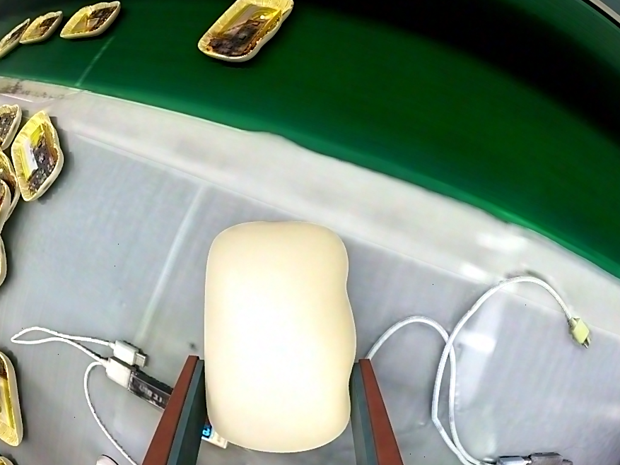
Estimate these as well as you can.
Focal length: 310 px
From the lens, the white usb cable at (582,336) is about 6 in away.
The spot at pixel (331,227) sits 8 in from the camera.
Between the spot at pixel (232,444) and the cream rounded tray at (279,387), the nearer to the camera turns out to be the cream rounded tray at (279,387).
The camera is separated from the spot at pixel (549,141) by 8 in.
